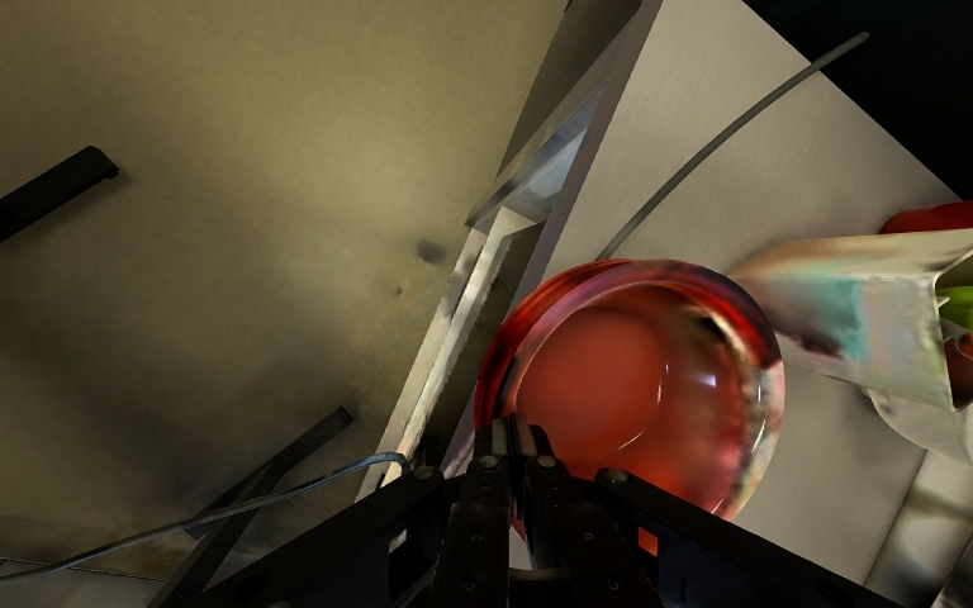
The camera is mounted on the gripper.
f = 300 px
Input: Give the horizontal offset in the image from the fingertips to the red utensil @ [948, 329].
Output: 8.5 inches to the right
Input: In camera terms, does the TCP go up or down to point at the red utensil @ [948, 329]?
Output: up
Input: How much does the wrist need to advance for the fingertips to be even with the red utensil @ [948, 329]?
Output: 0.6 inches
